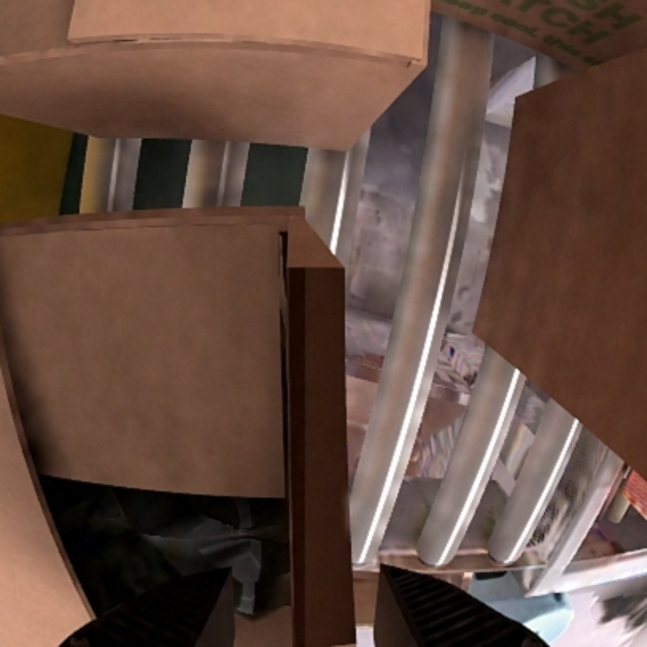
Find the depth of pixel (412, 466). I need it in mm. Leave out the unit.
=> 864
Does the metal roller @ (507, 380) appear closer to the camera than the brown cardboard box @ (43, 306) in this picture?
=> No
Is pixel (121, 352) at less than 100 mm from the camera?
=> Yes
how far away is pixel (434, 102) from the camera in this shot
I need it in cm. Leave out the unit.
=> 17.8
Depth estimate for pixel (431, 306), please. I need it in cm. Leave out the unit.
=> 19.4
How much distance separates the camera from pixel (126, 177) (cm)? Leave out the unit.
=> 17.8
